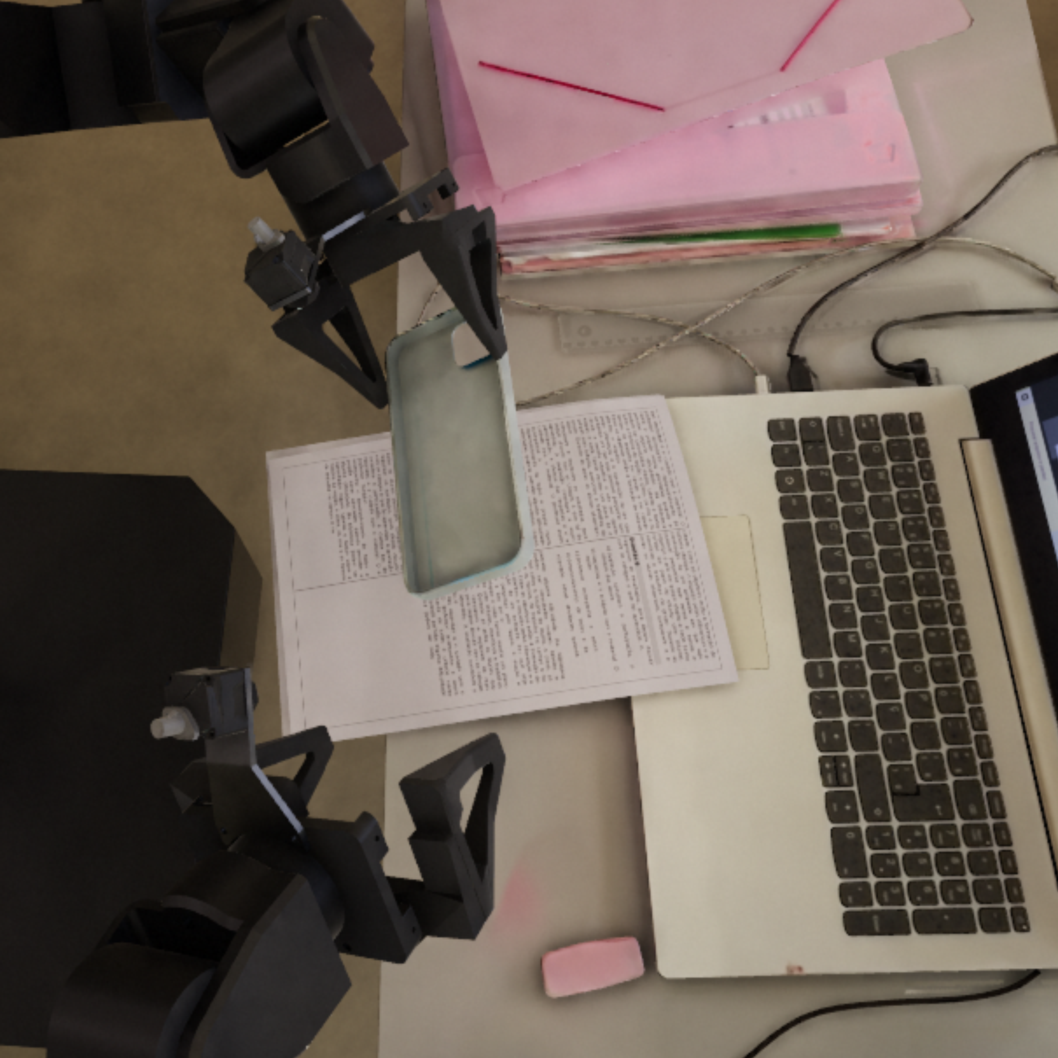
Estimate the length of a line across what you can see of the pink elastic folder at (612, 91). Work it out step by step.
Physical size: about 32.3 cm
Endpoints: (440, 115), (896, 53)
Size in the image = sqrt((896 - 440)^2 + (115 - 53)^2) = 460 px
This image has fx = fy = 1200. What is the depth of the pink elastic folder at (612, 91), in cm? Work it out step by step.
Depth = focal length * physical size / size in the image = 1200 * 32.3 / 460 = 84.3 cm
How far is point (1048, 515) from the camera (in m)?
0.79
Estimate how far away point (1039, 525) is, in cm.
79.6
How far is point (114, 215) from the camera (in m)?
1.84
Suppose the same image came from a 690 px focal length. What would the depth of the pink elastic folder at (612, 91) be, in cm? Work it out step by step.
Depth = focal length * physical size / size in the image = 690 * 32.3 / 460 = 48.4 cm
